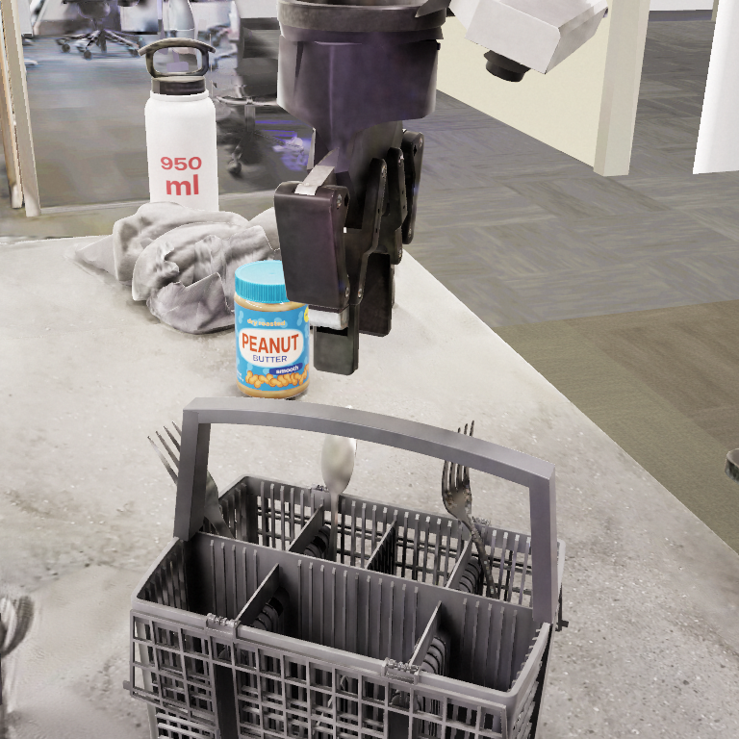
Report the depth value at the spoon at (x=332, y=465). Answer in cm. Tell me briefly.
Roughly 68 centimetres from the viewpoint.

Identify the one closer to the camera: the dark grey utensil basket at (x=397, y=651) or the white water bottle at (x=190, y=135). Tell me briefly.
Looks like the dark grey utensil basket.

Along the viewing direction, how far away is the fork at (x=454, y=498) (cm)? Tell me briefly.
Somewhere near 66 centimetres.

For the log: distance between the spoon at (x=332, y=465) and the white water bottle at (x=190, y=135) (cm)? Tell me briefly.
I get 82 centimetres.

